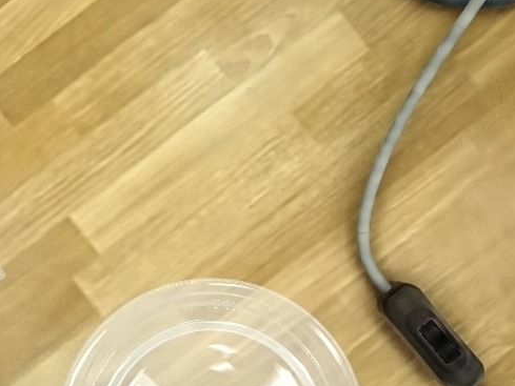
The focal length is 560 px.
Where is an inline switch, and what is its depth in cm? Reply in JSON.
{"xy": [400, 305], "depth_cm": 27.6}
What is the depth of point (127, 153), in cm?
29.3
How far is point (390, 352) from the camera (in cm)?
29.4
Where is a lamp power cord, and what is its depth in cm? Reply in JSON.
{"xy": [446, 43], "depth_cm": 26.5}
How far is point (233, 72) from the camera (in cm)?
29.2
